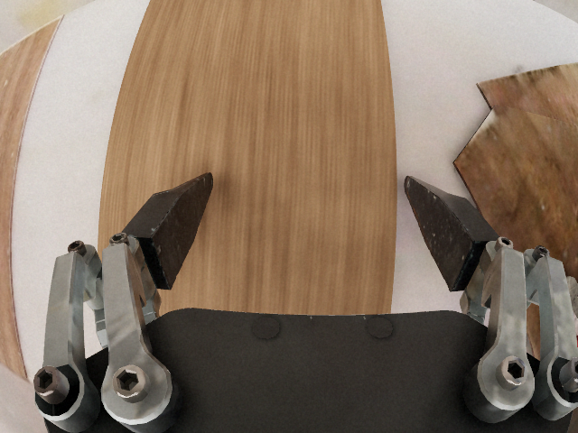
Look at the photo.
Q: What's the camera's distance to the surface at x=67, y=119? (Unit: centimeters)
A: 14.7 centimeters
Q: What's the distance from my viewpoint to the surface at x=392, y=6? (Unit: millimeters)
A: 132 millimeters
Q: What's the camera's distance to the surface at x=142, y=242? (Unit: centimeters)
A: 7.2 centimeters
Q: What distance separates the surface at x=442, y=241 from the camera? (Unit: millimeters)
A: 88 millimeters
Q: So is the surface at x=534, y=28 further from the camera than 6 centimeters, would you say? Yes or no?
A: yes
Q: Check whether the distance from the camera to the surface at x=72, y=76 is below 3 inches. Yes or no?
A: no
